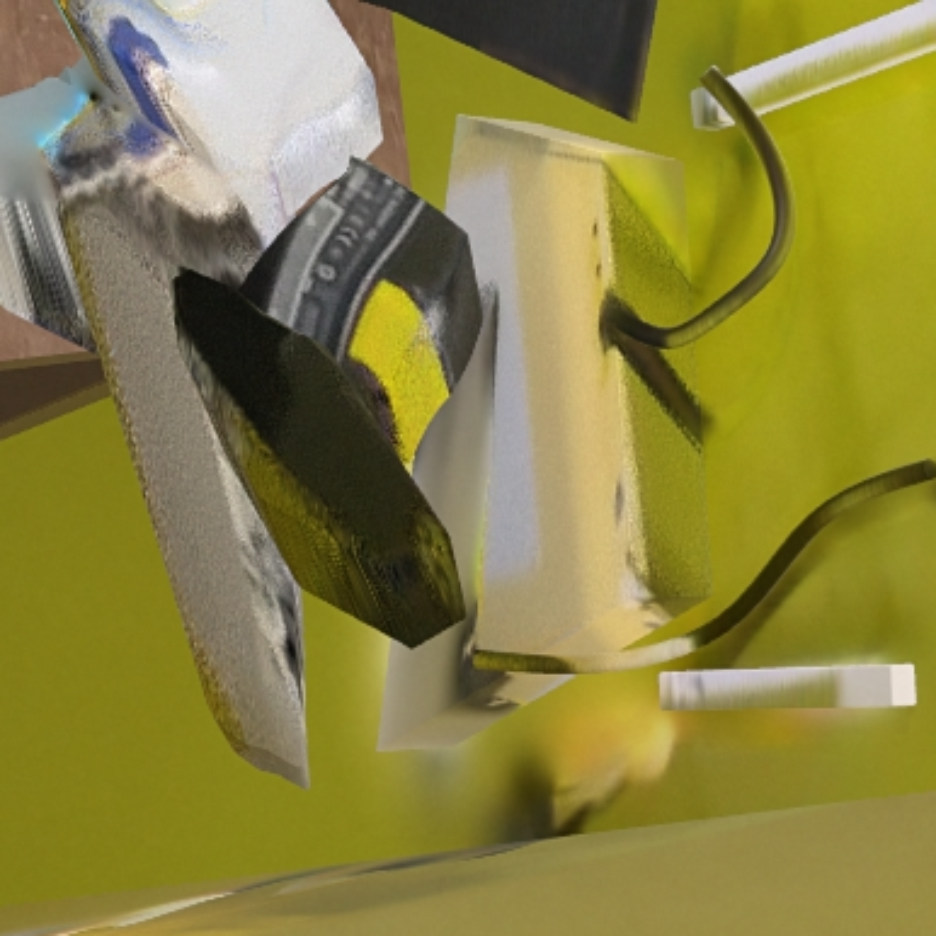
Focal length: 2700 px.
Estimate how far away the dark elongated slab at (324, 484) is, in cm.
91.8
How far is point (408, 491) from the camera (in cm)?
88.7
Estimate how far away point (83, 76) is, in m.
0.86
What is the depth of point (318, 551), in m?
0.87
